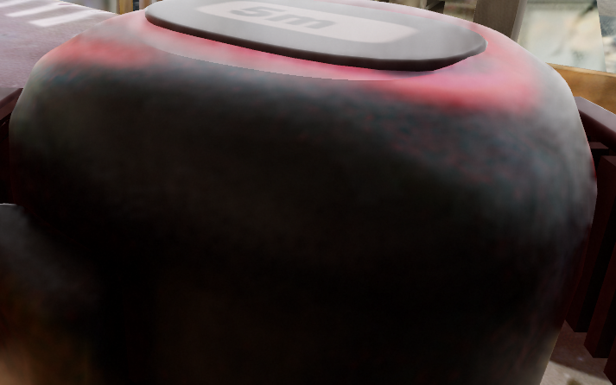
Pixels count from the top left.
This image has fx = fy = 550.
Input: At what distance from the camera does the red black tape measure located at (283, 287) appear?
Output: 4.1cm.
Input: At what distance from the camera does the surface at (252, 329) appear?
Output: 4.4cm.
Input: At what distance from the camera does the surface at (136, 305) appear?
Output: 4.8cm.
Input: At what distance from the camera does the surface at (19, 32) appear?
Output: 88.4cm.
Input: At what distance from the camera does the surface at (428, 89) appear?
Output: 4.9cm.
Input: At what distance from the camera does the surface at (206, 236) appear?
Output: 4.3cm.
